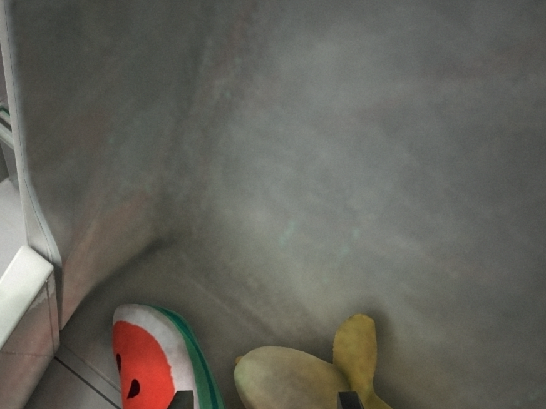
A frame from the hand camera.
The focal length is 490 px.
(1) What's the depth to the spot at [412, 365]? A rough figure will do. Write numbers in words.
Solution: twenty-six centimetres
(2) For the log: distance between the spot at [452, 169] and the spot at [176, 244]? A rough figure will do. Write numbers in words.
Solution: eighteen centimetres
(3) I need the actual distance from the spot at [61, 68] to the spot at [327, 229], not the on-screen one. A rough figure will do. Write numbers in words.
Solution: thirteen centimetres
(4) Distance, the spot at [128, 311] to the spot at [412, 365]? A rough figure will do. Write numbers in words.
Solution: fifteen centimetres
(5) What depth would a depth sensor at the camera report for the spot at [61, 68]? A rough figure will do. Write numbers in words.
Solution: fourteen centimetres
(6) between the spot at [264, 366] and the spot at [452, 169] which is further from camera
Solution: the spot at [264, 366]
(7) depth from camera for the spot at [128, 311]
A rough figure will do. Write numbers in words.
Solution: twenty-five centimetres
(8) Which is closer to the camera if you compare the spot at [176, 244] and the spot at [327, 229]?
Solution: the spot at [327, 229]
